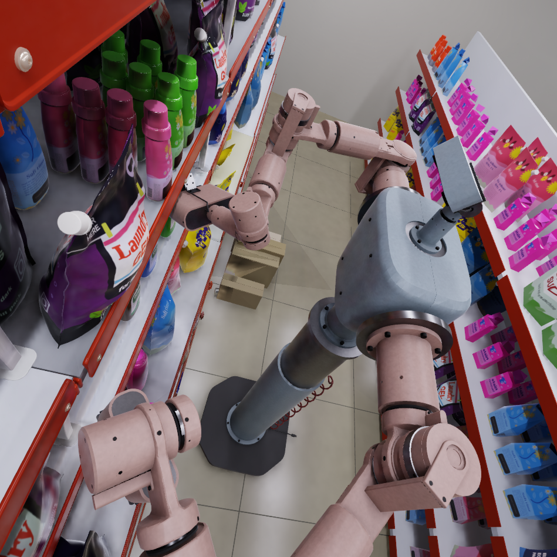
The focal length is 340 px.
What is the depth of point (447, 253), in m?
0.66
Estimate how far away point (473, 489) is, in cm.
42.1
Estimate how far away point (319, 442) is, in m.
1.85
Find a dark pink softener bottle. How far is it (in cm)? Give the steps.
Location: (91, 169)
Endpoints: (84, 77), (99, 183)
Apparent size = √((99 - 84)² + (183 - 77)²) = 107 px
Actual size ≈ 16.0 cm
Depth = focal length · actual size / apparent size = 340 · 16.0 / 107 = 50.8 cm
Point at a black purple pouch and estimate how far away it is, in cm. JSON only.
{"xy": [106, 269], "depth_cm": 37.0}
